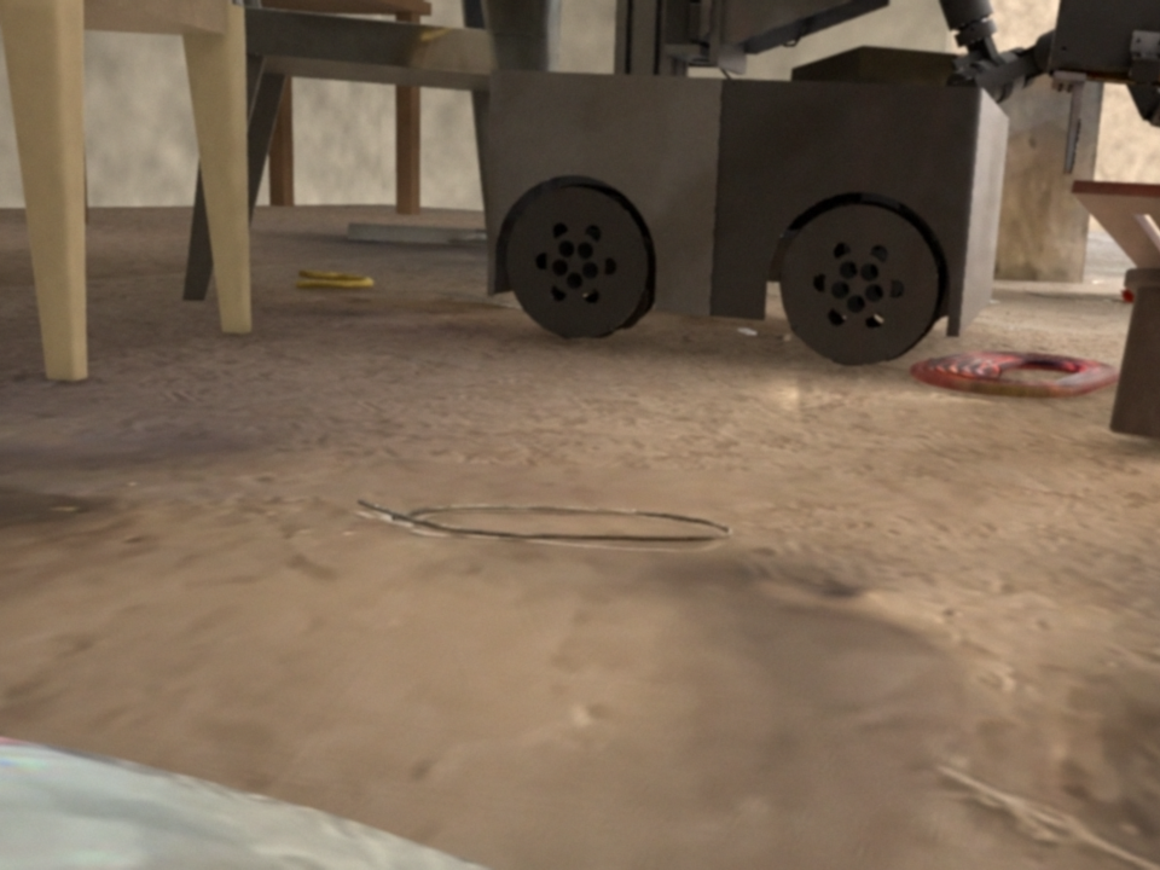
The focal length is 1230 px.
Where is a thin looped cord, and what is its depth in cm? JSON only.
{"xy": [442, 527], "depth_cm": 70.8}
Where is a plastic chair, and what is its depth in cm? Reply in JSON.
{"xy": [58, 86], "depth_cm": 105.2}
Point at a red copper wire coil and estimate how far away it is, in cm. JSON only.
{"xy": [972, 370], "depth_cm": 139.3}
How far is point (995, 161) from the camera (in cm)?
160.6
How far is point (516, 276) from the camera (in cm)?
148.0
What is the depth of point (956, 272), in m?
1.337
